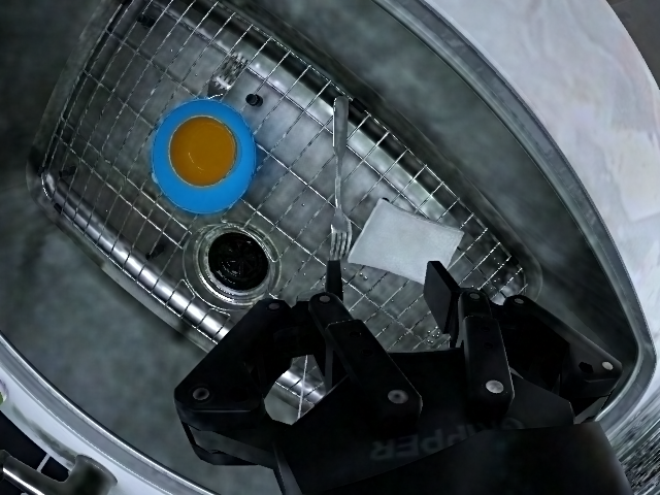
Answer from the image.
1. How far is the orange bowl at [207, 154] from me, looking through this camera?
330 mm
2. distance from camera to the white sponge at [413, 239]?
340 mm
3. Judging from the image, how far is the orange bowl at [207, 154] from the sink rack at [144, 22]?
198 mm
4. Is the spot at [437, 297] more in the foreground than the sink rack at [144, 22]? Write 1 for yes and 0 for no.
1
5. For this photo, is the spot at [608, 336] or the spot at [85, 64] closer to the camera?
the spot at [608, 336]
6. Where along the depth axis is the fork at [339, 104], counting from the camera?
306 mm
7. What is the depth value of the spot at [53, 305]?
281 mm
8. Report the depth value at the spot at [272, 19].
283 mm
